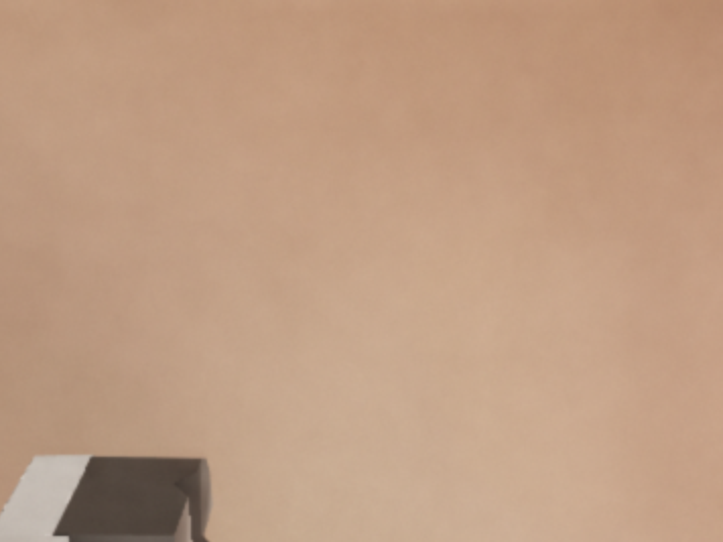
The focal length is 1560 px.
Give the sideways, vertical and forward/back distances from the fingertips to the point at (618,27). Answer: right by 3.5 cm, up by 0.3 cm and forward by 22.9 cm
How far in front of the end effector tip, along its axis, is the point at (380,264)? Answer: 22.7 cm
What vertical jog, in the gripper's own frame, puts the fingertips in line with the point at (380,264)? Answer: down by 5.3 cm
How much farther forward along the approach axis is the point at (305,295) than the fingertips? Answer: 22.6 cm
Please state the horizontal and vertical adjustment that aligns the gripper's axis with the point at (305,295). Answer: left by 3.7 cm and down by 6.0 cm
